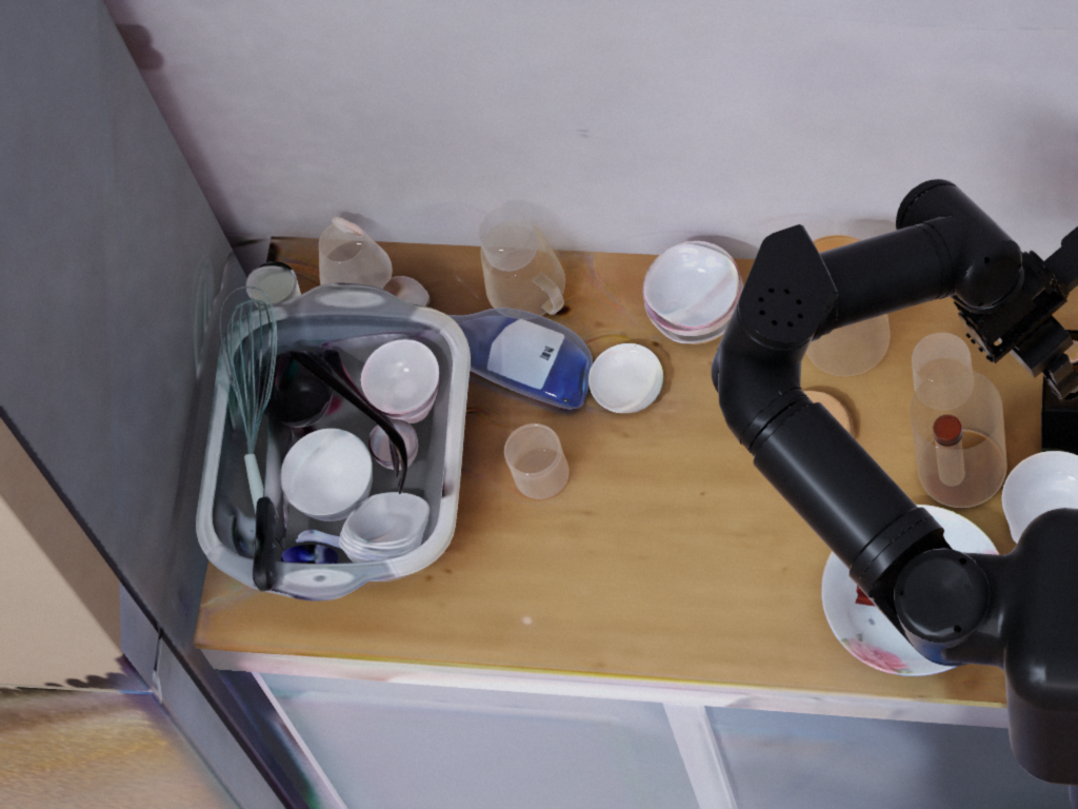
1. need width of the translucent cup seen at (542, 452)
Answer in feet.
~0.2 feet
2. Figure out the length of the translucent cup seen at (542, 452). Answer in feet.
~0.3 feet
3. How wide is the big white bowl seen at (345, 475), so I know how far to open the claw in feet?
~0.3 feet
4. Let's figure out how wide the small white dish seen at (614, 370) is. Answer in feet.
~0.3 feet
